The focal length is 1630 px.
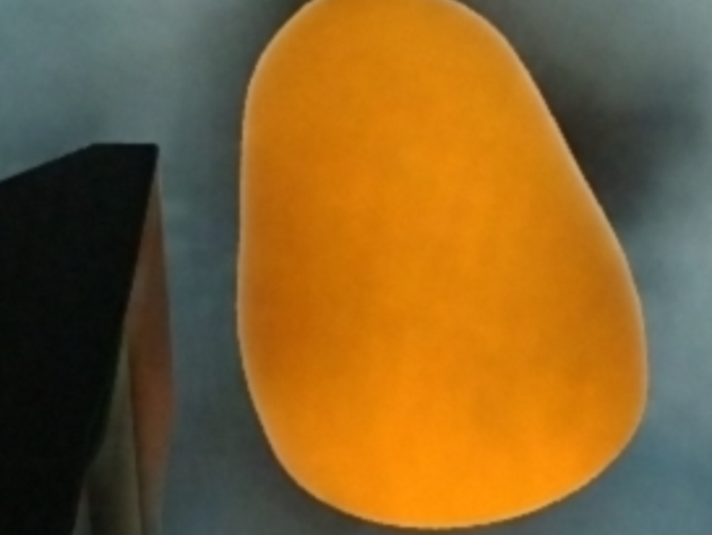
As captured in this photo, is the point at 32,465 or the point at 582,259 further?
the point at 582,259

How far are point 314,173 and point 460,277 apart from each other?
0.013 m

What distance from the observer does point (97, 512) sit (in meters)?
0.089

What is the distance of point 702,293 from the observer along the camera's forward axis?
0.153 metres

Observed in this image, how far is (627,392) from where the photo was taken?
0.125m

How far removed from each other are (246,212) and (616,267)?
1.13 inches

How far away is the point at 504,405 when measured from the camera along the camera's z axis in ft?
0.387

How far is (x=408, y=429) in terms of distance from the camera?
118 millimetres

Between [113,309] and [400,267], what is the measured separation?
1.00 inches

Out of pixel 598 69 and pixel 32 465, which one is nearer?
pixel 32 465

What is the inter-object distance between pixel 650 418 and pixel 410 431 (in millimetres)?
52

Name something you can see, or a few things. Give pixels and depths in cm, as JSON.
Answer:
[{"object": "orange yellow toy food", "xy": [494, 296], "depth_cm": 11.6}]

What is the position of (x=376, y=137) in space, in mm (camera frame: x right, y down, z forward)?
(1, -9, 113)

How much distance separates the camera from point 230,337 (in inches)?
5.80

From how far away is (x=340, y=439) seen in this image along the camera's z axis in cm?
12.1

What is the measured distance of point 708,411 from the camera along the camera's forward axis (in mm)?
165

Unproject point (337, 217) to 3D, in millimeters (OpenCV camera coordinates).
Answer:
(-1, -3, 115)

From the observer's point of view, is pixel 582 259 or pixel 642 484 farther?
pixel 642 484
